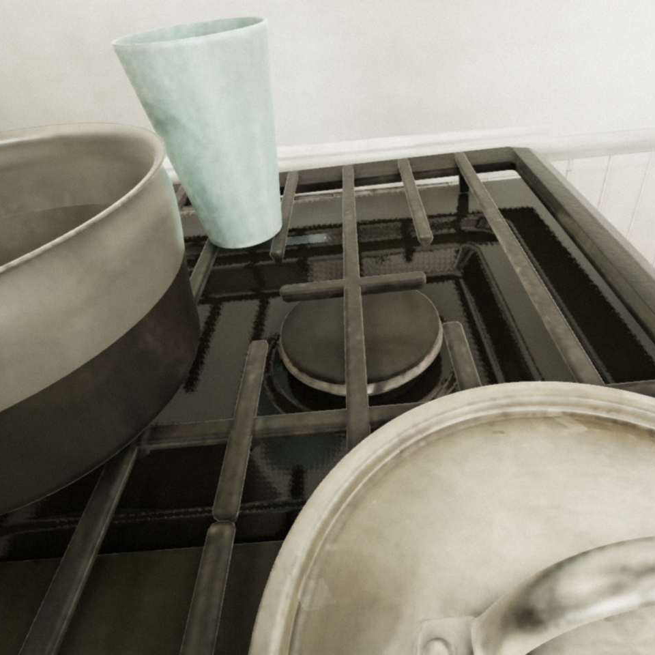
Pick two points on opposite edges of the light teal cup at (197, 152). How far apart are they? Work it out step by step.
True size: about 13.1 cm
Edges: (188, 23), (203, 227)
Size in the image = sqrt((203 - 188)^2 + (227 - 23)^2) = 205 px
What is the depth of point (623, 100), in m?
0.483
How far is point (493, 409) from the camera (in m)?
0.193
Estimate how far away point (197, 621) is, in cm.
14.5
